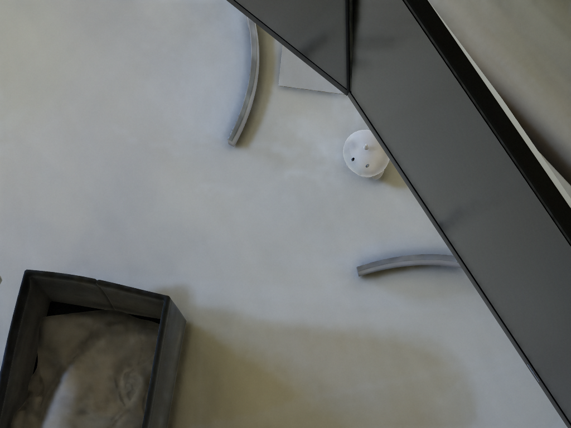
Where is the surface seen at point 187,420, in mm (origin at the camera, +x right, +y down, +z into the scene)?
(-99, 207, 1743)

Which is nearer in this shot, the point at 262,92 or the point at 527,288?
the point at 527,288

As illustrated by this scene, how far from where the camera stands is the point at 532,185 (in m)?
1.213

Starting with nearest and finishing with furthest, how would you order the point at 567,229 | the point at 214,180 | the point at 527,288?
the point at 567,229
the point at 527,288
the point at 214,180

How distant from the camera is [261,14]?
1.596m

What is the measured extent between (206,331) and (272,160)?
0.191 metres

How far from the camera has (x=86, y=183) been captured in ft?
5.925

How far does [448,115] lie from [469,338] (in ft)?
1.568

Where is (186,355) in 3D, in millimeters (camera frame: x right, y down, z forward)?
(-100, 143, 1758)

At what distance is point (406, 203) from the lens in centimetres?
178.2

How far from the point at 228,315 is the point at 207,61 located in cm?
27.2

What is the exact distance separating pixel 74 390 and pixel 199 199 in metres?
0.244

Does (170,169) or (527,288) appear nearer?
(527,288)

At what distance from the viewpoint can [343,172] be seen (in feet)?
5.884

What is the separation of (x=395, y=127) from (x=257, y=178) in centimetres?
31.9

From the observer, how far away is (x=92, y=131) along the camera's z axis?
1819mm

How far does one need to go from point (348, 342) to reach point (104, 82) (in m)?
0.377

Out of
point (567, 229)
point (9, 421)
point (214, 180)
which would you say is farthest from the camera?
point (214, 180)

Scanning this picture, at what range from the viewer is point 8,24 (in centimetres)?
185.1

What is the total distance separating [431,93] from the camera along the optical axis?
1.328 m

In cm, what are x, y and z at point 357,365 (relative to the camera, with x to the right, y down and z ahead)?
(7.2, 15.3, 174.6)

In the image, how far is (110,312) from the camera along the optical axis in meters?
1.743

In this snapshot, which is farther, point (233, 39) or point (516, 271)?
point (233, 39)
